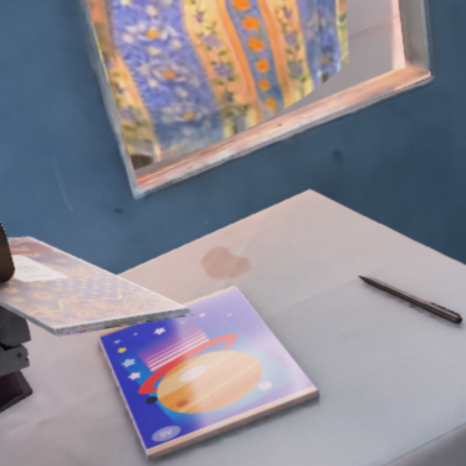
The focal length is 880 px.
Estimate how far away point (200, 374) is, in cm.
85.7
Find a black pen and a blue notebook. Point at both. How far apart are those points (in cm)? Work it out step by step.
Black pen: pixel (438, 311), depth ≈ 85.2 cm
Blue notebook: pixel (158, 389), depth ≈ 85.3 cm
Difference in the image plane ≈ 28.0 cm
Depth difference = 85.3 − 85.2 = 0.1 cm
Straight-line distance = √(difference in the image plane² + depth difference²) = √(28.0² + 0.1²) = 28.0 cm
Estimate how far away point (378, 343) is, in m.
0.843
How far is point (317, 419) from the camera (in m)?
0.769
